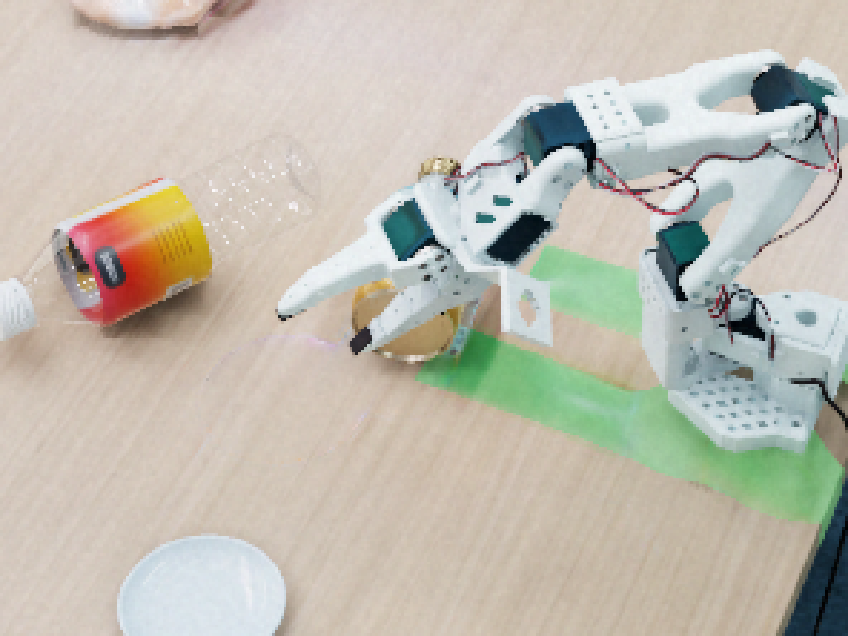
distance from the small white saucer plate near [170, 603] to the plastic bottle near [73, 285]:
0.21 m
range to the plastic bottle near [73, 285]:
1.75 m
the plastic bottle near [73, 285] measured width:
0.07 m
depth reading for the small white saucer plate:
1.64 m
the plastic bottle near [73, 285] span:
0.19 m
